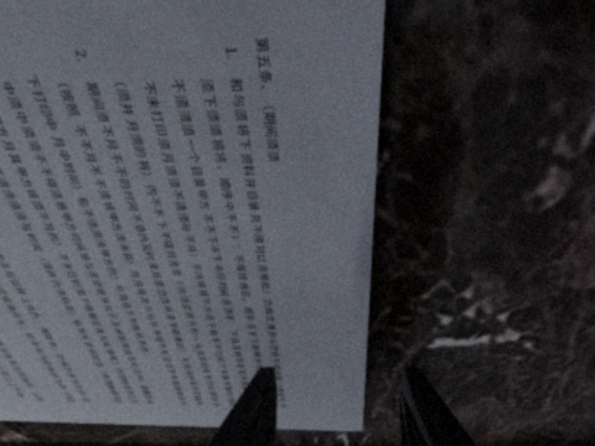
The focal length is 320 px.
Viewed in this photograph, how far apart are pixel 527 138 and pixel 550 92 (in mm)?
13

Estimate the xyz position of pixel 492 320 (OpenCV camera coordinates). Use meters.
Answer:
(0.082, 0.041, 0.127)

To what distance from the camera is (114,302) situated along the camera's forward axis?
0.470ft

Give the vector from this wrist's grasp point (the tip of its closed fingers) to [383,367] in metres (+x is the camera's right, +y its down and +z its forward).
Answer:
(0.028, 0.019, 0.050)

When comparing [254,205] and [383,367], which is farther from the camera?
[383,367]

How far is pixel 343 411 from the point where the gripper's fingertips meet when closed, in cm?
8.1

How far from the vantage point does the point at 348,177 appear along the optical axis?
0.339 ft

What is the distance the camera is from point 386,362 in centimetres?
14.6

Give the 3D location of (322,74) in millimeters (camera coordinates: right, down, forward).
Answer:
(8, -41, 90)

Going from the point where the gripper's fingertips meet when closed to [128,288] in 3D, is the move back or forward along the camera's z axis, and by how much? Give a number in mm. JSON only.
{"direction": "forward", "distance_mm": 41}

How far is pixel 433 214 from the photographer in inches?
4.27

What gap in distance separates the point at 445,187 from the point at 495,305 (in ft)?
0.190

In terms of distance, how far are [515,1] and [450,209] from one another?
0.060 m

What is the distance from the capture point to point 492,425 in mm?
159

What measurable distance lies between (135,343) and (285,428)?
0.291 feet

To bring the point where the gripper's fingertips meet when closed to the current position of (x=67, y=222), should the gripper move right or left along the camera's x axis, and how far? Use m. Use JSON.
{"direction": "left", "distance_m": 0.094}

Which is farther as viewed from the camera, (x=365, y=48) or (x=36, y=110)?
(x=36, y=110)

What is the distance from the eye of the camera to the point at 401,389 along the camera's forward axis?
9.7 centimetres

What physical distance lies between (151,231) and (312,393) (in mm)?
106

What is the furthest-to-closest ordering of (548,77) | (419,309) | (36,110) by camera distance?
1. (419,309)
2. (36,110)
3. (548,77)

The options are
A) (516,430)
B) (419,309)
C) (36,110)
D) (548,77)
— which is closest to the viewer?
(548,77)

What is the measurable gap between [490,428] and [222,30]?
0.213 meters

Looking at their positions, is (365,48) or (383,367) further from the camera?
(383,367)

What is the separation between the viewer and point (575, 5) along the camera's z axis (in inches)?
2.99

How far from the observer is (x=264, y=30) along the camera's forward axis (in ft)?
0.286

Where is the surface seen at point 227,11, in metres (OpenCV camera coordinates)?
(-0.018, -0.055, 0.087)

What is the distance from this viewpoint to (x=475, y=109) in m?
0.091
